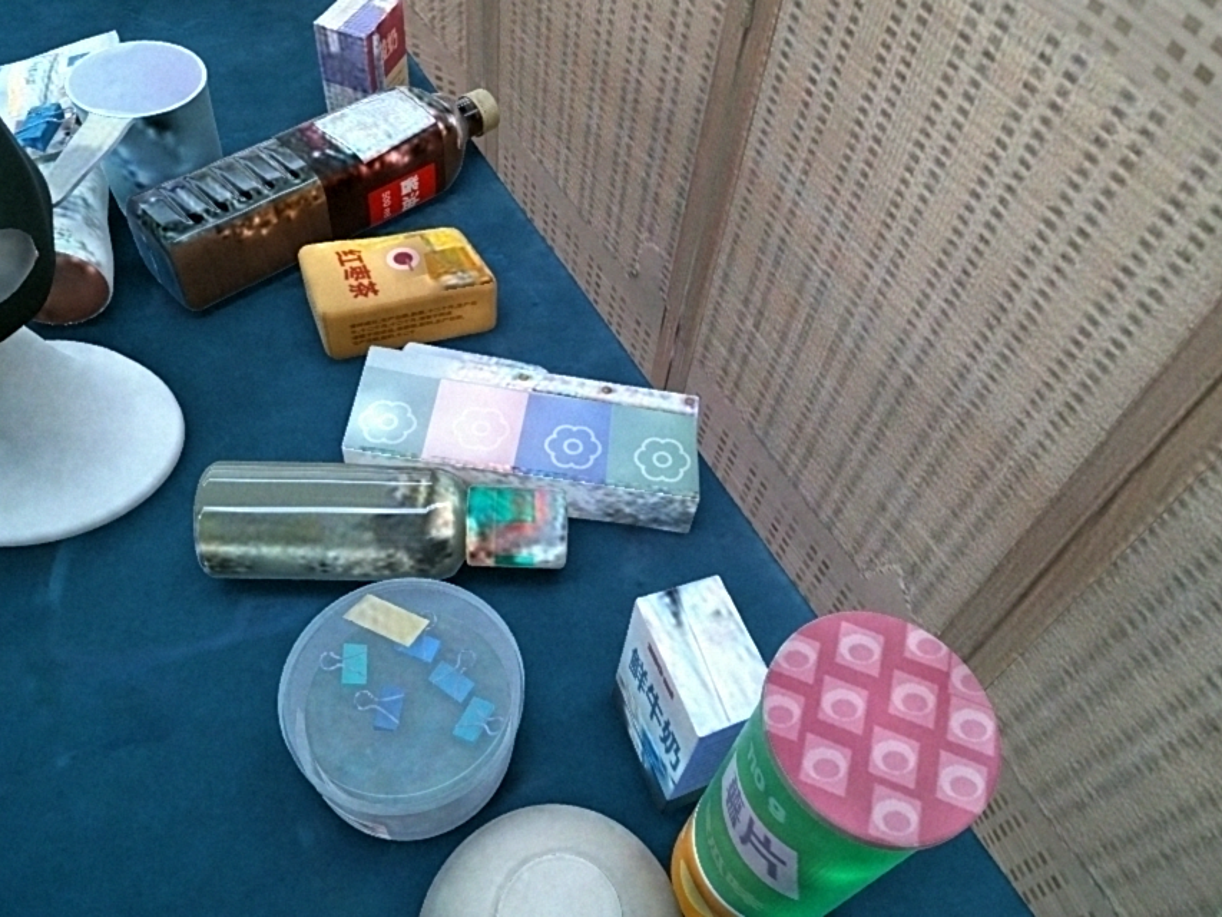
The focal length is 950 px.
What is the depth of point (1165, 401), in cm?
57.1
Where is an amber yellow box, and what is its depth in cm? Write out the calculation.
Pixel: (411, 284)
Edges: (309, 305), (489, 270)
Size in the image = sqrt((489 - 309)**2 + (305 - 270)**2) = 183 px
Physical size ~ 11.1 cm
Distance from the camera = focal length * physical size / size in the image = 950 * 11.1 / 183 = 57.6 cm
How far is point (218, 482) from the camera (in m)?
0.465
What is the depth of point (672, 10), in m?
0.845
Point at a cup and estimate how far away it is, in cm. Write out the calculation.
Pixel: (116, 89)
Edges: (71, 138), (213, 111)
Size in the image = sqrt((213 - 71)**2 + (138 - 111)**2) = 145 px
Physical size ~ 8.7 cm
Distance from the camera = focal length * physical size / size in the image = 950 * 8.7 / 145 = 57.0 cm
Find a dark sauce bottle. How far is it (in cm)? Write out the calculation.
Pixel: (340, 195)
Edges: (144, 261), (482, 119)
Size in the image = sqrt((482 - 144)**2 + (261 - 119)**2) = 367 px
Physical size ~ 25.6 cm
Distance from the camera = focal length * physical size / size in the image = 950 * 25.6 / 367 = 66.3 cm
